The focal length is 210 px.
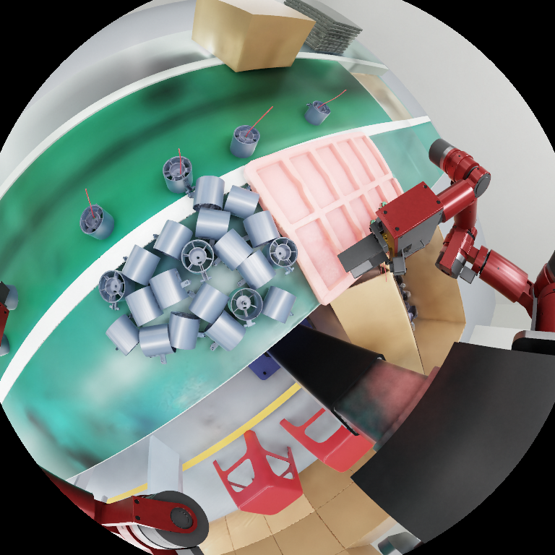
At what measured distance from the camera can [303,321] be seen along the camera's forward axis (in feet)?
3.829

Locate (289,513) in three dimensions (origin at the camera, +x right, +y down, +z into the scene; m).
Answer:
(0.086, 1.700, 0.810)

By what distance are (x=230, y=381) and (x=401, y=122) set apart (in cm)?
152.9

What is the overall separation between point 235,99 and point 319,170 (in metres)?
0.293

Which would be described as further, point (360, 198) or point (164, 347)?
point (360, 198)

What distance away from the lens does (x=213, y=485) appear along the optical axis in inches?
36.65

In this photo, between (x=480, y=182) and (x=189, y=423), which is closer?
(x=480, y=182)

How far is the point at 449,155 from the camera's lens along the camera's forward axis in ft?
0.749

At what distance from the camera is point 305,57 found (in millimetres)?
471

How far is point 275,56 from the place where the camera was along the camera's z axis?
14.48 inches

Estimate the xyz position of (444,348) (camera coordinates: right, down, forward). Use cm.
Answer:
(73.8, 31.5, 68.5)

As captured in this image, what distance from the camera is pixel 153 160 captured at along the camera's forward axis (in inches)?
13.04

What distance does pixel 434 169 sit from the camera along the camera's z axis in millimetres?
684

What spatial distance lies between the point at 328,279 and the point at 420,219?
25.5 cm

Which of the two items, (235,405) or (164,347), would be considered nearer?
(164,347)

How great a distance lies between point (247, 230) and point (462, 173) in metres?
0.394

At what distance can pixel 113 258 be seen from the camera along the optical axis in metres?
0.301

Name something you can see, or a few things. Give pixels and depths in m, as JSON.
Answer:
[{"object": "carton", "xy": [259, 44], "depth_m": 0.301}, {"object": "red stool", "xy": [349, 444], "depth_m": 0.804}, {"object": "grey fan housing", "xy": [255, 274], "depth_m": 0.345}, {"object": "white rail", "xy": [77, 293], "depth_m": 0.271}]
